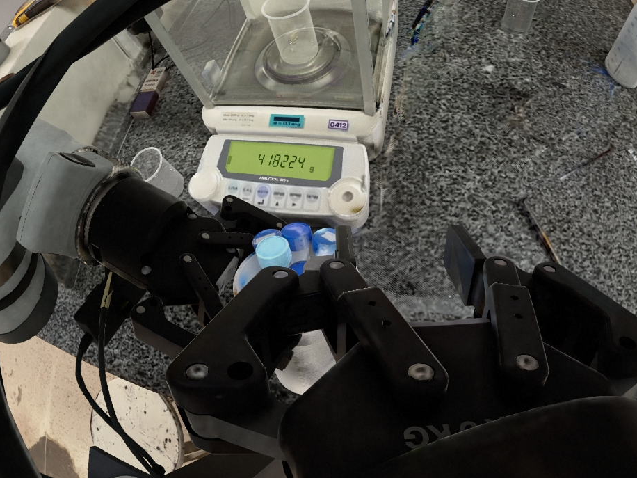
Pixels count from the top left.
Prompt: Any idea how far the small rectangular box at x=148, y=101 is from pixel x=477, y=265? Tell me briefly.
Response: I'd say 58.4 cm.

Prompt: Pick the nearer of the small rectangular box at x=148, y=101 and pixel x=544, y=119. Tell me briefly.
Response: Going with pixel x=544, y=119.

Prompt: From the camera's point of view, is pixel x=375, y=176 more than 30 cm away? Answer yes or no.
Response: Yes.

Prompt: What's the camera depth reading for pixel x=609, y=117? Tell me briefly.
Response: The depth is 40.4 cm.

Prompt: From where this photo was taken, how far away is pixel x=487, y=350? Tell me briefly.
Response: Estimated at 8.4 cm.

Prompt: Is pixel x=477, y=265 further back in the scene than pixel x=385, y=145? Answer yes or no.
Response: No.

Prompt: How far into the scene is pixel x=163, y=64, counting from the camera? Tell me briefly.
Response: It's 58.6 cm away.

